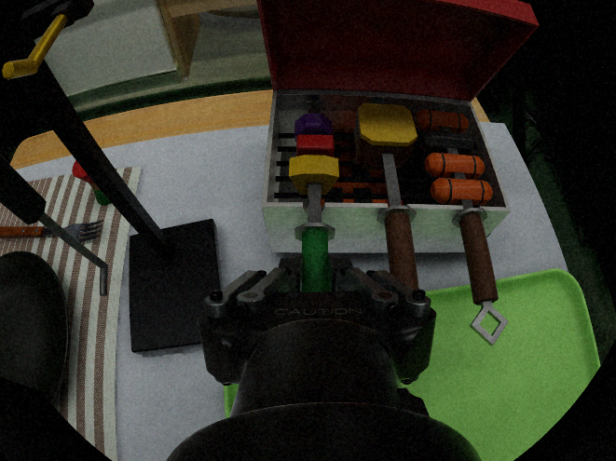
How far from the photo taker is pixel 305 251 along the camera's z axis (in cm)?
22.6

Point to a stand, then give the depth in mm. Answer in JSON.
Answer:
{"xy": [166, 265], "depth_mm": 296}

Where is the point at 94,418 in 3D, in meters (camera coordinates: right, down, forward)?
(-0.201, 0.177, 0.239)

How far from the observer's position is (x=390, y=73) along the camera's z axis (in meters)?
0.30

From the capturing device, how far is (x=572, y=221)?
1060 millimetres

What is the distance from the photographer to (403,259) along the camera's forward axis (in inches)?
8.69

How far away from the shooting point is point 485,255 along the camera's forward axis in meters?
0.22

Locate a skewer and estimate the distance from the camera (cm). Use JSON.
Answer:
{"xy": [479, 291], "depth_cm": 21.3}

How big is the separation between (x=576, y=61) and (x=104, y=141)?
4.866 ft

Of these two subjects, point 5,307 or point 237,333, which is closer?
point 237,333

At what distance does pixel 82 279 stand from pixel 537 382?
47.9 cm

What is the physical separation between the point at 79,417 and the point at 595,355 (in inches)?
20.69

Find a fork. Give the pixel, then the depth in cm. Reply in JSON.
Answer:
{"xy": [32, 231], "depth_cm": 31.8}

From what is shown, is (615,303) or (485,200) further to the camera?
(615,303)

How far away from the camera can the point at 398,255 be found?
8.78 inches

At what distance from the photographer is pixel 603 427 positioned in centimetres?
0.9

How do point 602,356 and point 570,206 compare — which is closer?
point 602,356

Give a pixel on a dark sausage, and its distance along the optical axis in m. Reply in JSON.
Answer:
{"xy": [461, 142], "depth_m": 0.273}

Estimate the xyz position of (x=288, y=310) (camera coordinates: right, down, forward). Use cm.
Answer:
(-0.8, 3.1, 12.9)

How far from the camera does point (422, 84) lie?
0.980ft

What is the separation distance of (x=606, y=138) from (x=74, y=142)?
1.35 metres
